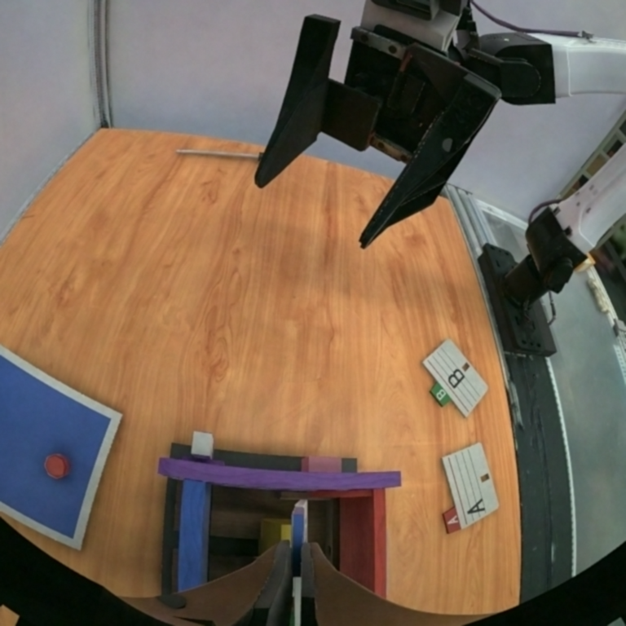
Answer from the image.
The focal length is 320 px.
So how far away from us is the card near <462, 476> in this picture? -> 28.8cm
So how far away from us is the whitish block near <203, 449> in this picture? -> 17.9cm
So how far away from us is the red panel near <372, 570> in this picture? -> 14.2cm
So how far away from us is the surface at <174, 71> in this picture? -> 43.5cm
So how far away from us is the surface at <160, 584> in this picture? -> 17.5cm
